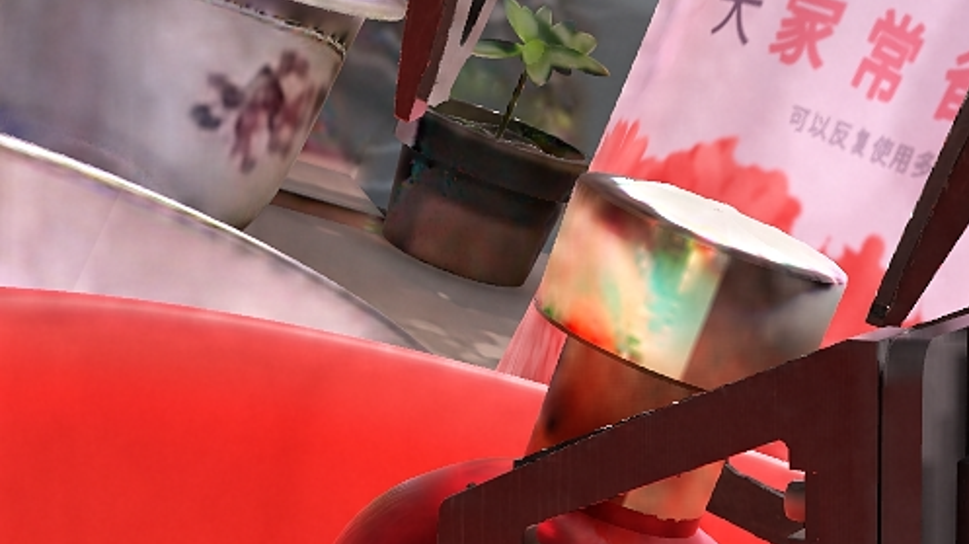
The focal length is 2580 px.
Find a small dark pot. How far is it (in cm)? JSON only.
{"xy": [449, 209], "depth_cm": 150.5}
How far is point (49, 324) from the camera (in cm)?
50.0
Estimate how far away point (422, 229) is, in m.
1.514
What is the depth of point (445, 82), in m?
0.421
